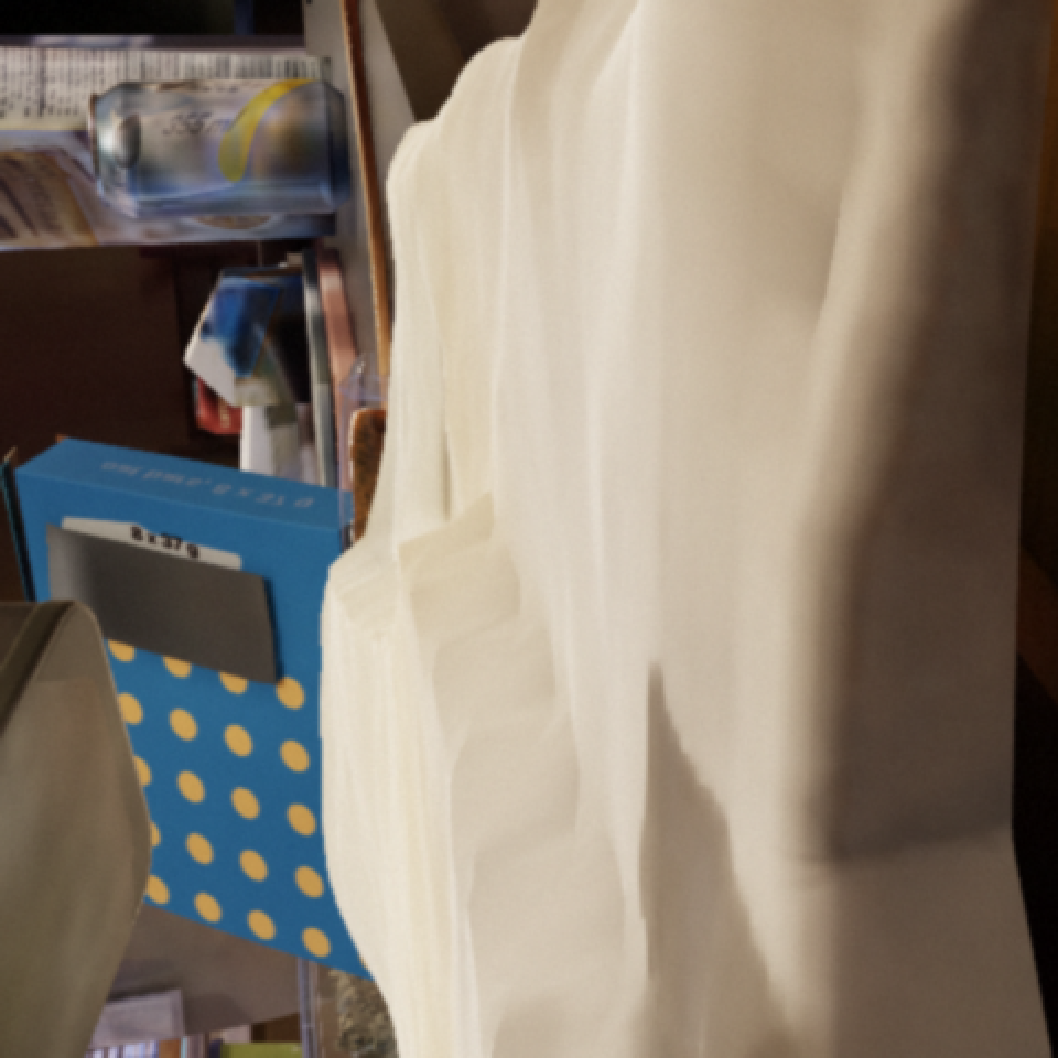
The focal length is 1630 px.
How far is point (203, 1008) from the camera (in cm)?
132.3
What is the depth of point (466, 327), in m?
0.222
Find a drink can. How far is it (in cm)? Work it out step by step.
Location: (303, 153)
Edge pixels: (90, 148), (347, 148)
Size in pixels = 347 − 90 = 257 px
True size ≈ 11.9 cm
Depth = focal length × true size ÷ size in pixels = 1630 × 11.9 ÷ 257 = 75.5 cm
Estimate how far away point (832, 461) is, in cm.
7.4
